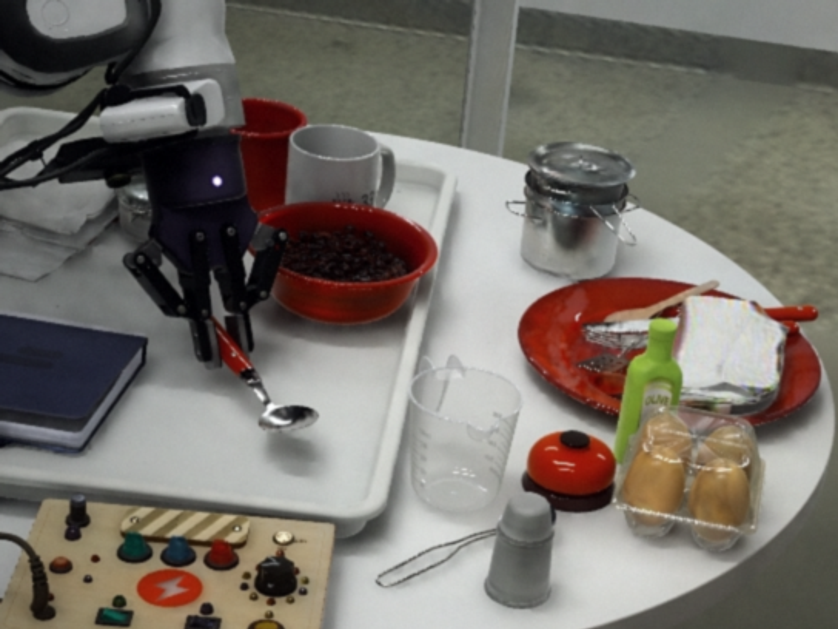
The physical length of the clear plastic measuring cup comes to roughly 0.11m.
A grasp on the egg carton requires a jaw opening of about 0.11m.
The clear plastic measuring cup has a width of 0.07m.
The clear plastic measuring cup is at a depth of 1.35m.
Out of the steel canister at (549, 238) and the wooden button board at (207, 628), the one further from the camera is the steel canister.
